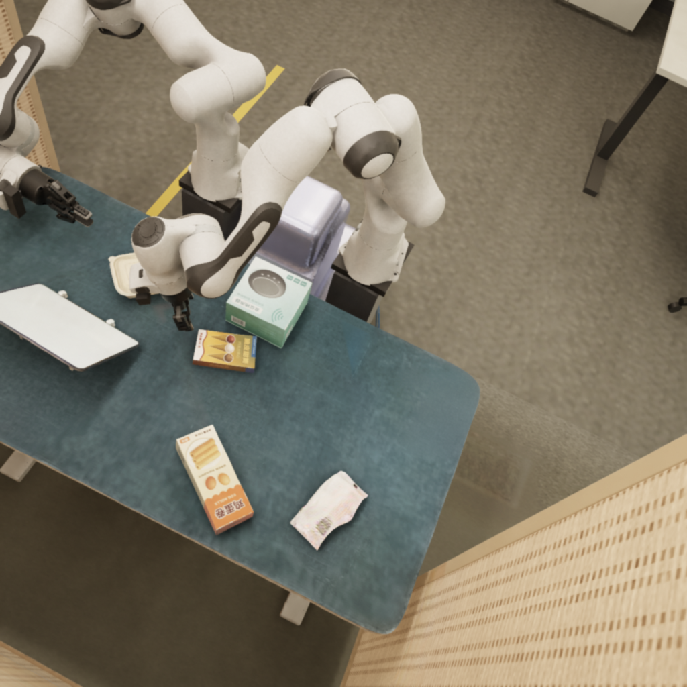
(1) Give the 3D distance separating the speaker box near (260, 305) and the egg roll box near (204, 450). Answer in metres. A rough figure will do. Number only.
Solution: 0.4
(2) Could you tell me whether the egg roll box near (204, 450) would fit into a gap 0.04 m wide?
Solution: No.
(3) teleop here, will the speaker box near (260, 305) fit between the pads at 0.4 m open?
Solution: Yes.
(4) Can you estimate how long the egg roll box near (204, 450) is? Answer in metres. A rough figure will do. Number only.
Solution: 0.2
